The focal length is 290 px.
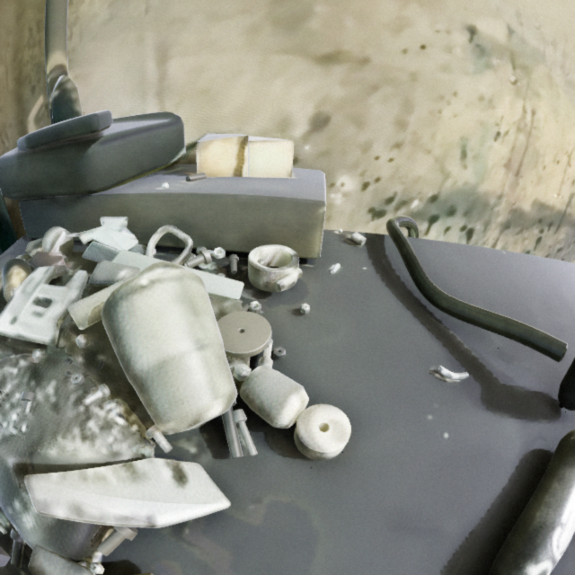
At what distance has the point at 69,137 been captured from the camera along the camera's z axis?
0.390 feet

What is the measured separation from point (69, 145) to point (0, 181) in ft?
0.333

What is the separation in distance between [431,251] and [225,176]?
0.153 meters

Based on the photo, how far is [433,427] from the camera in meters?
0.090

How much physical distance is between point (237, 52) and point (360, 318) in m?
0.215

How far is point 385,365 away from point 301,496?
62 millimetres

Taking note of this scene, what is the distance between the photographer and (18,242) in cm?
17.7

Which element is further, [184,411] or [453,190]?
[453,190]

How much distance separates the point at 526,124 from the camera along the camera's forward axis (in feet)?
0.608

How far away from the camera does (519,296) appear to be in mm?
156

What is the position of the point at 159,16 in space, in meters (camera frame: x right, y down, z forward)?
(-0.103, -0.219, 0.149)

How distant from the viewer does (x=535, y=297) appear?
157 millimetres

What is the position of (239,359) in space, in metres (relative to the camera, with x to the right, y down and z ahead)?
(-0.017, 0.026, 0.102)

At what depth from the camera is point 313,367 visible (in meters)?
0.111

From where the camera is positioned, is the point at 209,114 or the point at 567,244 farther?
the point at 567,244

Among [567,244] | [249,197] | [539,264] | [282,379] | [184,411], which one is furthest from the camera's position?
[567,244]

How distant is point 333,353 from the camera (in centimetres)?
11.7
